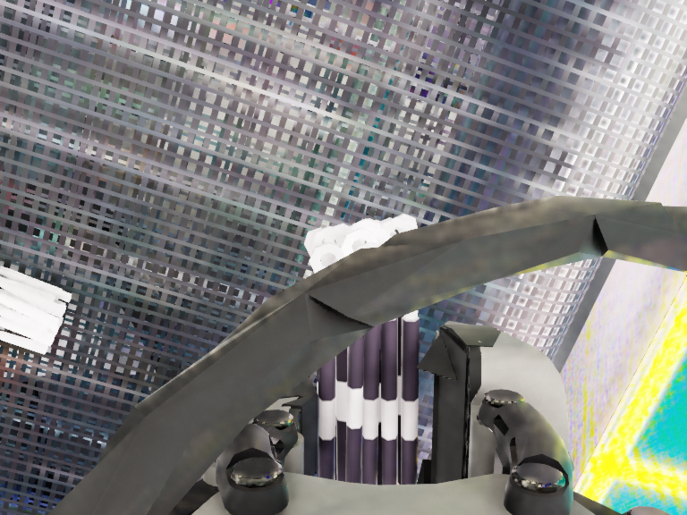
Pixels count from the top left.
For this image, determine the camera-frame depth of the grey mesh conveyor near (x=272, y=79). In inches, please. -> 9.5 inches or so.
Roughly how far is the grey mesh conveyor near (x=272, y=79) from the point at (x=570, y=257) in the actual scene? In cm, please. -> Best guess: 19.5 centimeters.
